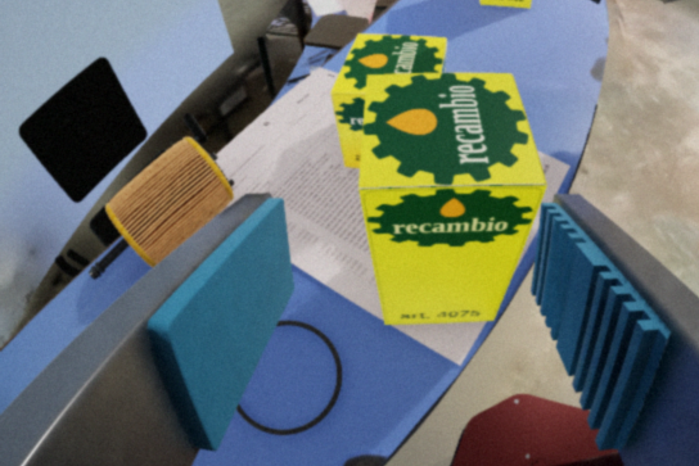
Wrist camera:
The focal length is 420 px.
Operator: If the gripper moves 40 centimetres in the direction it points, is it still short of the orange oil filter at (171, 202), or not?
A: No
B: Yes
Robot: A
Operator: does the spot at pixel (332, 207) fall within 40 centimetres of gripper tips
A: No
B: Yes
Robot: B
Operator: Please find the distance between the spot at pixel (125, 193) and the gripper's fingertips.
A: 13.7 centimetres
B: 3.4 centimetres
C: 27.5 centimetres
D: 6.8 centimetres
Robot: C
Operator: How far should the hand move laterally to line up with the orange oil filter at (171, 202)?
A: 17.4 centimetres to the left
B: 17.4 centimetres to the right
Robot: A
